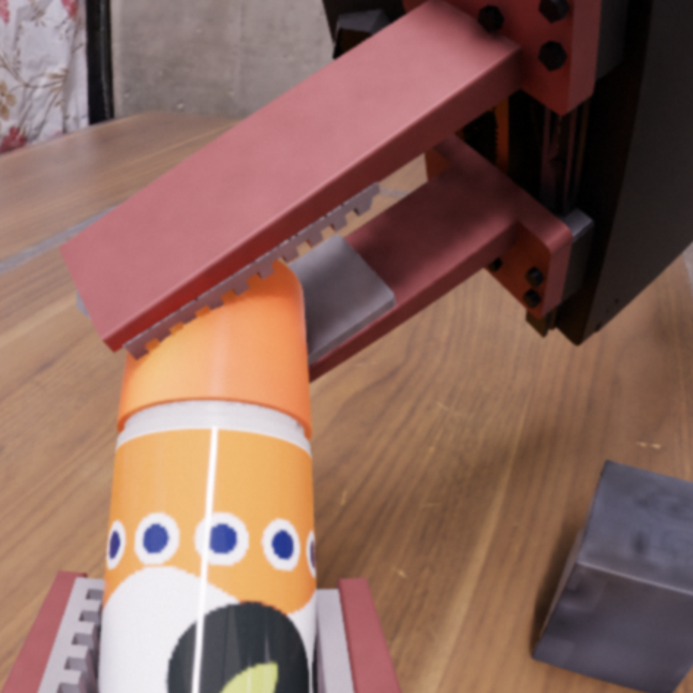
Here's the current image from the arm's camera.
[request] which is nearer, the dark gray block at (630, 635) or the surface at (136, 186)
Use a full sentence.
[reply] Of the dark gray block at (630, 635) and the surface at (136, 186), the shallower in depth is the dark gray block at (630, 635).
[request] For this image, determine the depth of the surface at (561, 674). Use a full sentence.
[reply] Measured from the camera, the surface at (561, 674) is 206 mm away.
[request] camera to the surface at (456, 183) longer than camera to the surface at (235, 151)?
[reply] Yes
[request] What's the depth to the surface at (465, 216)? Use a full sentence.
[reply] In camera coordinates, the surface at (465, 216) has a depth of 124 mm.
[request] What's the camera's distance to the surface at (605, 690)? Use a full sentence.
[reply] The surface at (605, 690) appears at a camera distance of 199 mm.
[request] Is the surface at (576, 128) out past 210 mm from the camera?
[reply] No
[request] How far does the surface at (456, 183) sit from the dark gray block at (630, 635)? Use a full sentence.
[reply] Going straight from the dark gray block at (630, 635) to the surface at (456, 183) covers 153 mm.
